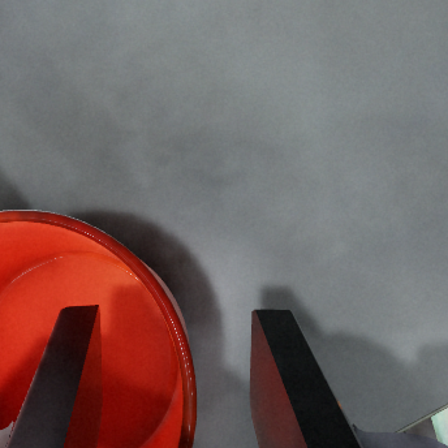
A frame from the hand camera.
To reach pixel column 425, row 156, how far do I go left or right, up or down, forward or back? Reply in plain English. -> You'd move 5.5 cm right, 2.9 cm up and 3.0 cm forward.
For pixel column 30, row 283, what's the left/right correction for the gripper? Reply in plain English. -> It comes to 3.2 cm left.
Approach-axis distance from fingertips to pixel column 30, row 283, please. Reply in plain English. -> Approximately 2.7 cm.
From the gripper's perspective, how far above or below its aim is pixel column 30, row 283? Reply in plain English. -> Shift 0.1 cm up to line up.
